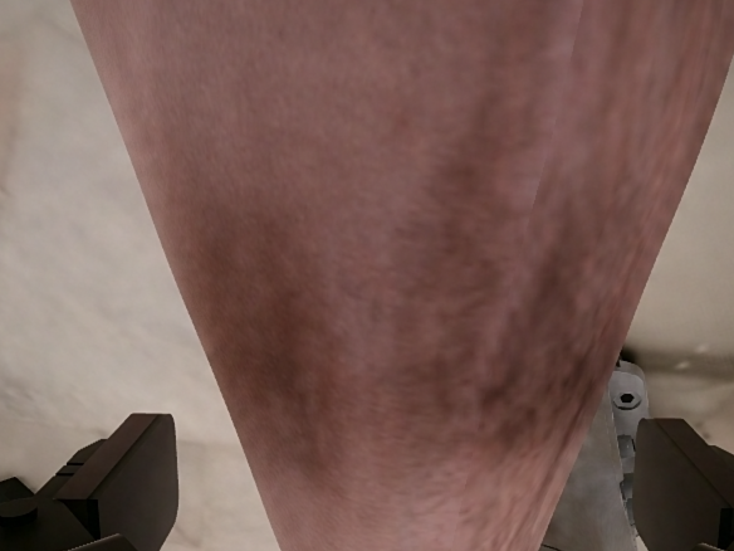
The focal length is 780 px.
Can you see whether pixel (275,261) or pixel (587,44) is farther from the camera? Tell me briefly. Between pixel (275,261) and pixel (587,44), the object deeper in the scene is pixel (275,261).
How much distance separates the camera from pixel (553,367)? Tell me briefly. The range from the camera to pixel (553,367) is 11.0 cm.
So how far away from us is pixel (660,466) in this picture? Tell me briefly. The estimated depth of pixel (660,466) from the camera is 12.9 cm.
depth check: pixel (73,117) vs pixel (626,316), which is farther
Tell me briefly. Given pixel (73,117) and pixel (626,316), the farther one from the lens is pixel (73,117).
Report the depth value at pixel (141,169). Tell me briefly. The z-distance from the camera to pixel (141,169) is 13.5 cm.
dist pixel (73,117) to pixel (275,261)? Tell me briefly. The actual distance between pixel (73,117) and pixel (275,261) is close to 38.3 cm.
What is the Euclidean distance between pixel (626,316) and pixel (660,466)? Tell me briefly. Taking depth into account, pixel (626,316) and pixel (660,466) are 3.0 cm apart.
Estimate, in the real 3D scene, the distance from pixel (587,44) to pixel (141,169). Tell me briefly. The distance of pixel (587,44) from pixel (141,169) is about 7.9 cm.
